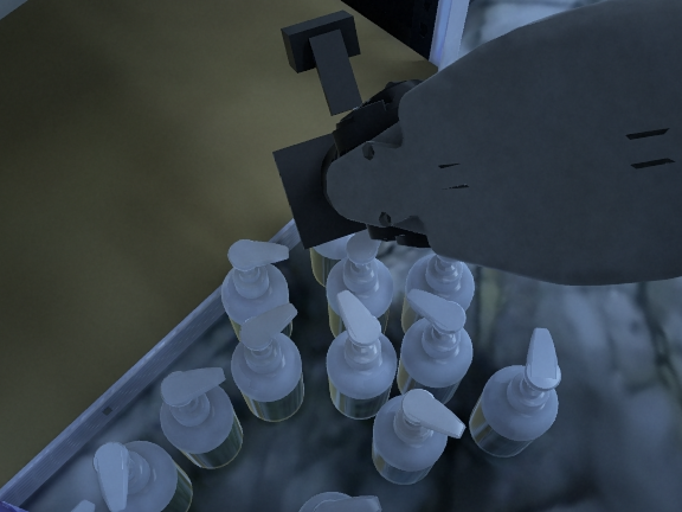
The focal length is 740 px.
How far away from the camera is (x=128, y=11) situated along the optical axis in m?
0.77

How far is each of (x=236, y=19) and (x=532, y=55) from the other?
58.0 centimetres

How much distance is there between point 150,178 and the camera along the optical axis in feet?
2.24

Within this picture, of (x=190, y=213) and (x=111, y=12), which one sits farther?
(x=111, y=12)

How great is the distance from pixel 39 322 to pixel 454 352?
346 mm

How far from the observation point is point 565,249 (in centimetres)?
25.6

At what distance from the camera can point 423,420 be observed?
1.583 ft

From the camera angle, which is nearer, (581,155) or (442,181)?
(581,155)

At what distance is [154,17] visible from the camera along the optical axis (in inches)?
30.22

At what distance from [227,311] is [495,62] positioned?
0.38 meters

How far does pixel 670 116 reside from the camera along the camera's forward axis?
21.8 centimetres

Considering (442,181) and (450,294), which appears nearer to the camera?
(442,181)

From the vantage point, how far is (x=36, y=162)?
68.9 centimetres

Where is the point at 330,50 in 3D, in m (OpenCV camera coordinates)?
(-0.006, -0.125, 0.452)

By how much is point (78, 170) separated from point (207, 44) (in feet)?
0.61

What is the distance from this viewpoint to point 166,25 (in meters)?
0.76

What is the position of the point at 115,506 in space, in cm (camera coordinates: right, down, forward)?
(-14.1, 15.7, 46.0)
